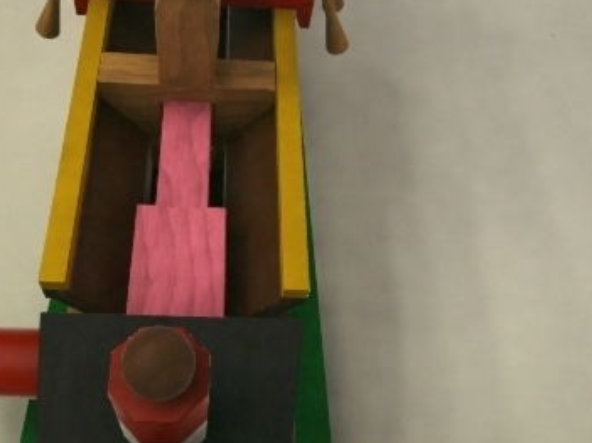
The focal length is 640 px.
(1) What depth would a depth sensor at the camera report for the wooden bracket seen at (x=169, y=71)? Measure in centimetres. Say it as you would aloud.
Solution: fifteen centimetres
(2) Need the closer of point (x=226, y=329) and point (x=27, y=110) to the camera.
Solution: point (x=226, y=329)
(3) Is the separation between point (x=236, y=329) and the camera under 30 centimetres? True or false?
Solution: true
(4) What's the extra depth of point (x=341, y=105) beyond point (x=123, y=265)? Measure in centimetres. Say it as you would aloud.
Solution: fourteen centimetres
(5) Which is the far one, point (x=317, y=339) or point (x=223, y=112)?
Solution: point (x=317, y=339)
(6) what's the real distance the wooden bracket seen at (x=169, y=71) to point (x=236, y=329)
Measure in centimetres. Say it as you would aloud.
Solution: seven centimetres
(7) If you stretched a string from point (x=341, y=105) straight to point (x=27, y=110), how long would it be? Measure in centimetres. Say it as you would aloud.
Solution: fourteen centimetres
